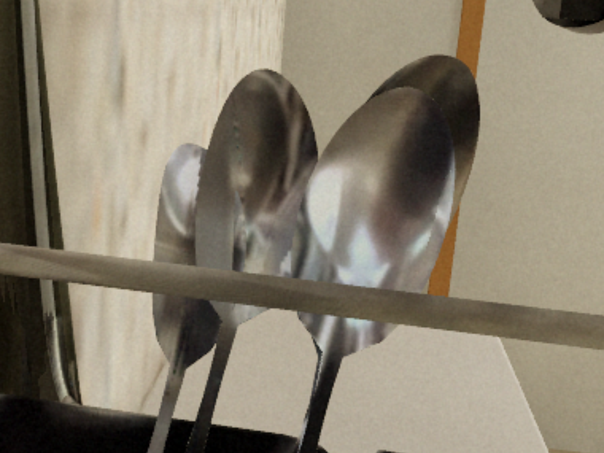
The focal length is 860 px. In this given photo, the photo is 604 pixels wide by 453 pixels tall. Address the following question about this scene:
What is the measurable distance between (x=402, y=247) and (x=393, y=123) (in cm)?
3.7

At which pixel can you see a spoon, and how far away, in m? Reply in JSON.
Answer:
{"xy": [183, 332], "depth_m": 0.271}

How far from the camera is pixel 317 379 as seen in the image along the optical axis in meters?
0.25

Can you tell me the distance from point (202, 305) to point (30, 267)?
3.98 inches

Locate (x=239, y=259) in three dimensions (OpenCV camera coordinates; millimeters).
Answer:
(-20, 11, 275)

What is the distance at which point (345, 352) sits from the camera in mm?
245

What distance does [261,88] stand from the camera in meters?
0.28

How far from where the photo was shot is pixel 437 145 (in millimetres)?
253

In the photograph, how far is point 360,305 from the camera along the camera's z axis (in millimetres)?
175

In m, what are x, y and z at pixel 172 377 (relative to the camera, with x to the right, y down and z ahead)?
(-0.040, 0.047, 0.265)

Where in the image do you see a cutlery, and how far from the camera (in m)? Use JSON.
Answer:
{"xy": [375, 201], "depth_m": 0.258}

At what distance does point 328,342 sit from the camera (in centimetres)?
24.7

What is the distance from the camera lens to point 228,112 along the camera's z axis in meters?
0.28

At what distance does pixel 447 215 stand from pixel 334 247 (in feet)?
0.11

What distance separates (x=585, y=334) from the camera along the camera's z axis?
0.17 metres

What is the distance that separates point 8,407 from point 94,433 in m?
0.03
